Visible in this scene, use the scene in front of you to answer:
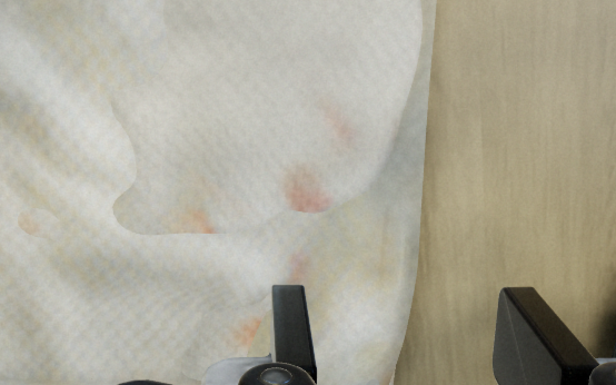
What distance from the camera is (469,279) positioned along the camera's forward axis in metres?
0.300

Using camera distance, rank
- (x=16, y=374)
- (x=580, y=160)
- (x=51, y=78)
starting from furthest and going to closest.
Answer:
1. (x=580, y=160)
2. (x=16, y=374)
3. (x=51, y=78)

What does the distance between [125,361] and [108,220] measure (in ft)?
0.176

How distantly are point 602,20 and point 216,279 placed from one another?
0.168m

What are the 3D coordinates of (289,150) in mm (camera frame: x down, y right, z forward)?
(-14, -6, 265)

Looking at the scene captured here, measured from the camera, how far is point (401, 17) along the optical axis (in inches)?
10.25

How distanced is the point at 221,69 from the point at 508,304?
0.131 metres

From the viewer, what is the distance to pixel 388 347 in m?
0.294

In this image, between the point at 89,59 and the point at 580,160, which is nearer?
the point at 89,59

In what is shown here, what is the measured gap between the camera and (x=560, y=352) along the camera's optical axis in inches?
5.35

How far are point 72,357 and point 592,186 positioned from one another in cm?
20.4

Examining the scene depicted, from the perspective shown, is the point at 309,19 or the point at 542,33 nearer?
the point at 309,19

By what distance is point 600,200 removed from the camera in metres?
0.304

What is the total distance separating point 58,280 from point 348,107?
0.115 m

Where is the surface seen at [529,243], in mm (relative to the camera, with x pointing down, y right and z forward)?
(20, 86, 302)

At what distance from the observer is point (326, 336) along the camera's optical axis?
0.281 metres

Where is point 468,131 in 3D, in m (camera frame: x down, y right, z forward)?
(-0.022, 0.059, 0.283)

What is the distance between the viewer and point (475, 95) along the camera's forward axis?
11.00 inches

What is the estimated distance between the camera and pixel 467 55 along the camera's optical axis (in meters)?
0.274

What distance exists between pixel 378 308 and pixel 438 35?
3.97 inches

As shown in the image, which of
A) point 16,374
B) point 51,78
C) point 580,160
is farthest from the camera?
point 580,160

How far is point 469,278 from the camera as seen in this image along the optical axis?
0.985ft

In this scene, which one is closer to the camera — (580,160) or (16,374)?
(16,374)
